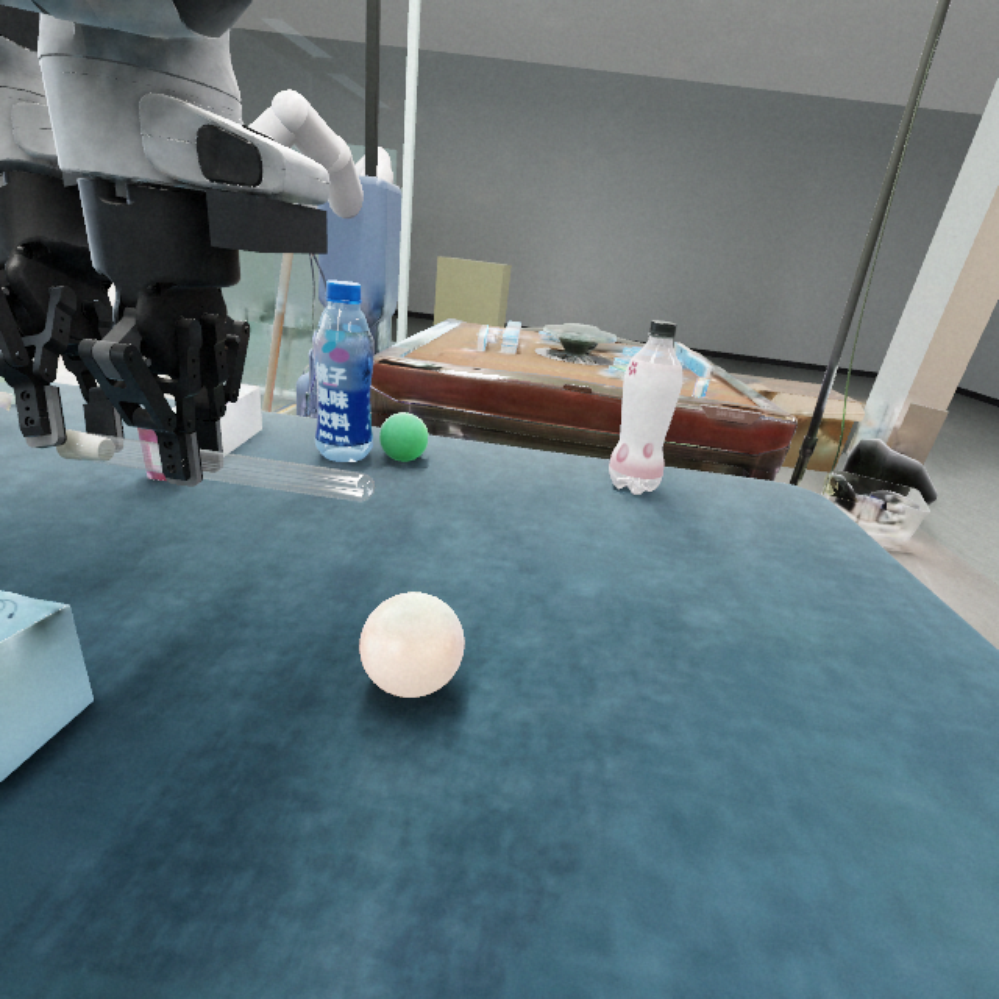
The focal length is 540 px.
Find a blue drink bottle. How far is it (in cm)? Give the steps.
Pixel: (348, 361)
Edge pixels: (343, 302), (343, 461)
Size in the image = 461 - 302 = 159 px
Physical size: about 18.4 cm
Distance = focal length * physical size / size in the image = 540 * 18.4 / 159 = 62.5 cm
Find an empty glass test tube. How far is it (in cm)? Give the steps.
Pixel: (312, 481)
Edge pixels: (201, 463), (374, 489)
Size in the image = sqrt((374 - 201)^2 + (489 - 463)^2) = 175 px
Physical size: about 11.6 cm
Distance = focal length * physical size / size in the image = 540 * 11.6 / 175 = 35.8 cm
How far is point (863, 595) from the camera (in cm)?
52.3
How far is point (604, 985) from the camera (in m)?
0.216
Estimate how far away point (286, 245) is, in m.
0.295
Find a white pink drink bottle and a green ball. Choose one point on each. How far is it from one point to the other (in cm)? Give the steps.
White pink drink bottle: pixel (659, 367), depth: about 62.0 cm
Green ball: pixel (401, 431), depth: about 66.6 cm
Offset in the image plane: about 31.0 cm
Depth offset = 66.6 - 62.0 = 4.6 cm
Distance = sqrt(offset in the image plane^2 + depth offset^2) = sqrt(31.0^2 + 4.6^2) = 31.3 cm
